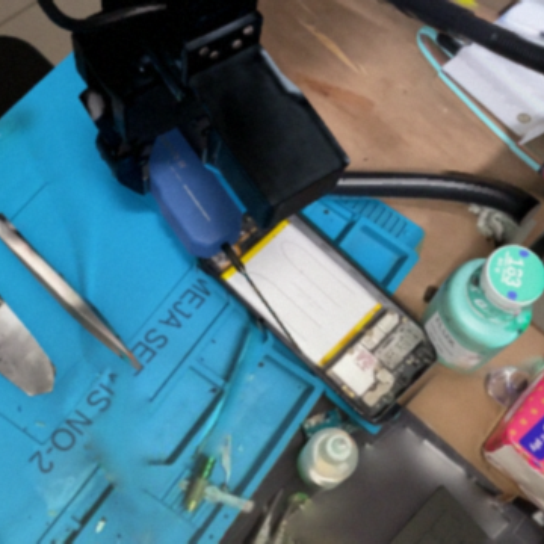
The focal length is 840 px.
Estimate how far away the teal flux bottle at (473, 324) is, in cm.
53.5
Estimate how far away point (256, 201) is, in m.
0.377
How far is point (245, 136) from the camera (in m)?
0.374
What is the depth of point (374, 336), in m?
0.576
